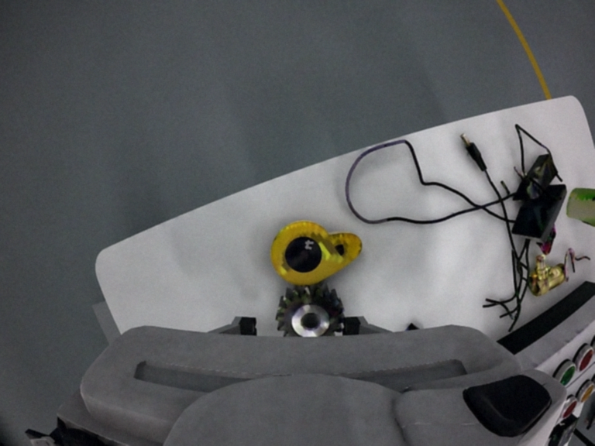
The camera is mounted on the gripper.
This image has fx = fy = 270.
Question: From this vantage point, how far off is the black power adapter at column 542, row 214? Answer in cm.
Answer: 16.5

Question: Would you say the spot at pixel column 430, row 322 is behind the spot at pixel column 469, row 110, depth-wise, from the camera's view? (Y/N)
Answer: N

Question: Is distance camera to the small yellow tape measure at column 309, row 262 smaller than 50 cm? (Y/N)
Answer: Y

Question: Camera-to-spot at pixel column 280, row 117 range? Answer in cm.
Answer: 95.7

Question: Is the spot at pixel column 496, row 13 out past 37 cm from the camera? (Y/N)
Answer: Y

